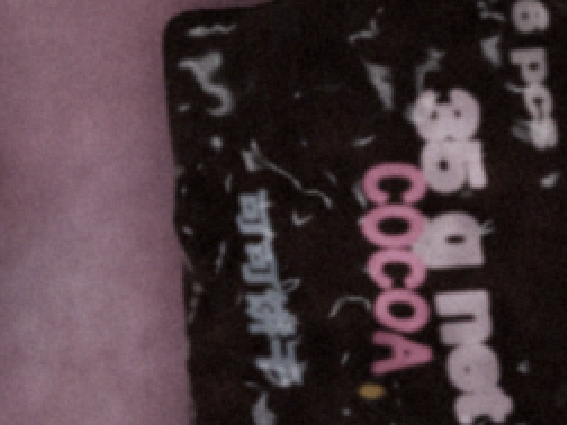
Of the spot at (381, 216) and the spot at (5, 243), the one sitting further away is the spot at (5, 243).
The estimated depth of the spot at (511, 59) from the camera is 18.4 cm.
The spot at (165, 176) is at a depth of 21.2 cm.
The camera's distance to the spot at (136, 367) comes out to 21.6 cm.
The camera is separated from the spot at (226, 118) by 19.6 cm.
